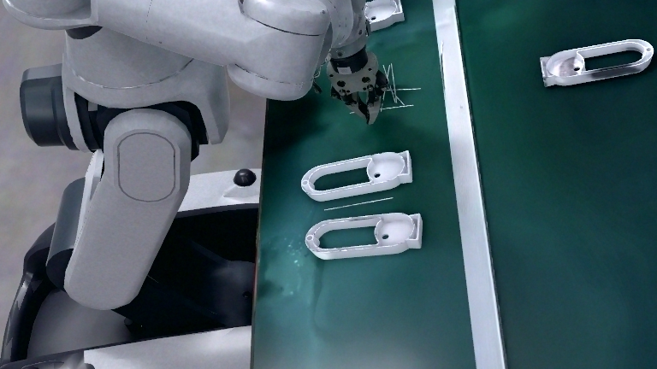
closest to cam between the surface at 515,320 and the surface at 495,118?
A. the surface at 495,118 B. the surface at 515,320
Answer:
B
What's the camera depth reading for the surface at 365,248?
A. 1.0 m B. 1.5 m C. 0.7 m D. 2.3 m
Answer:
B
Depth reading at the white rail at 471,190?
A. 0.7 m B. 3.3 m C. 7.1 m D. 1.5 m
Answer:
D
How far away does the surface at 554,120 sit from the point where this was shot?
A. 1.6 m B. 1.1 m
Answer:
A
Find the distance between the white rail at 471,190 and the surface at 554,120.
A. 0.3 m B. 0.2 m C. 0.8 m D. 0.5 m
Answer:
B
